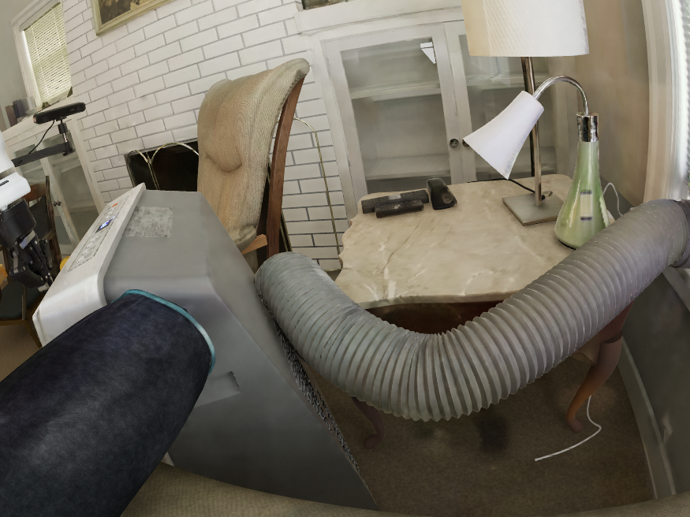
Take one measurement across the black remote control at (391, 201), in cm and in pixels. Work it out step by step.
Real size ≈ 18.5 cm
Edge pixels: (362, 207), (428, 195)
Size in the image = √((428 - 362)² + (207 - 195)²) = 67 px
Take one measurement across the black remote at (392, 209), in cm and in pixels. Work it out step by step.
Real size ≈ 13.0 cm
Edge pixels: (375, 212), (423, 204)
Size in the image = √((423 - 375)² + (212 - 204)²) = 49 px
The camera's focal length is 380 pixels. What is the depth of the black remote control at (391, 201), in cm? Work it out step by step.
Distance from the camera = focal length × real size / size in the image = 380 × 18.5 / 67 = 104.9 cm
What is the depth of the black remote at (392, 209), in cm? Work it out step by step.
Distance from the camera = focal length × real size / size in the image = 380 × 13.0 / 49 = 100.8 cm
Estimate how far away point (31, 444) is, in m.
0.17
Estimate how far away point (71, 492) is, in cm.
17.3
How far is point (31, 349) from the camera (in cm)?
171.7
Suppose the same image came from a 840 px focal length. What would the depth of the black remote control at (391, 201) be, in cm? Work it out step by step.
Distance from the camera = focal length × real size / size in the image = 840 × 18.5 / 67 = 231.9 cm
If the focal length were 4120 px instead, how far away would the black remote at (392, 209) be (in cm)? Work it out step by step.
Distance from the camera = focal length × real size / size in the image = 4120 × 13.0 / 49 = 1093.1 cm
